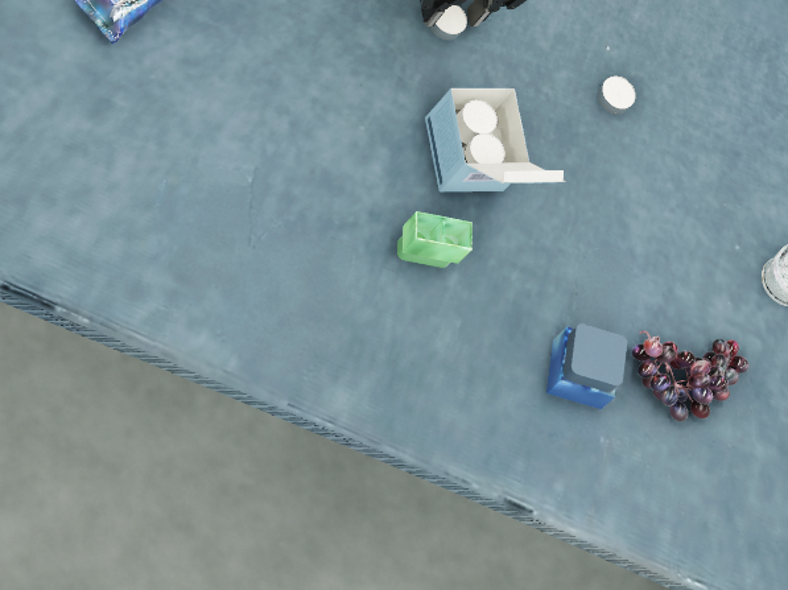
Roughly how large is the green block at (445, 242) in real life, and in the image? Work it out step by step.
True size ~ 7.0 cm
Endpoints: (402, 234), (470, 247)
Size in the image = sqrt((470 - 402)**2 + (247 - 234)**2) = 69 px
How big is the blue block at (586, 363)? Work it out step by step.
True size ~ 8.1 cm
Endpoints: (576, 402), (597, 327)
Size in the image = sqrt((597 - 576)**2 + (402 - 327)**2) = 78 px
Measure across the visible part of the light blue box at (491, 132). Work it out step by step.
True size ~ 10.9 cm
Endpoints: (485, 88), (501, 191)
Size in the image = sqrt((501 - 485)**2 + (191 - 88)**2) = 104 px
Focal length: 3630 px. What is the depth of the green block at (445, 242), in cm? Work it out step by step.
Depth = focal length * true size / size in the image = 3630 * 7.0 / 69 = 368.3 cm
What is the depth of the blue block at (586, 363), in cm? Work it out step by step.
Depth = focal length * true size / size in the image = 3630 * 8.1 / 78 = 377.0 cm
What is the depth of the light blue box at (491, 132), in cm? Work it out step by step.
Depth = focal length * true size / size in the image = 3630 * 10.9 / 104 = 380.5 cm
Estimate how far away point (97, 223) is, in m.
3.558
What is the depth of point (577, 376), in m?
3.647
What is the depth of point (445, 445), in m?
3.615
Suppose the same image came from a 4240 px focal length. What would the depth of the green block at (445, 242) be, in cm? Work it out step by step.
Depth = focal length * true size / size in the image = 4240 * 7.0 / 69 = 430.1 cm
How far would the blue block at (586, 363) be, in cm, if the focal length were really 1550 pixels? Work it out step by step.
Depth = focal length * true size / size in the image = 1550 * 8.1 / 78 = 161.0 cm
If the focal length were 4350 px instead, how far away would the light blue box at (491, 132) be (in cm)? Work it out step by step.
Depth = focal length * true size / size in the image = 4350 * 10.9 / 104 = 455.9 cm
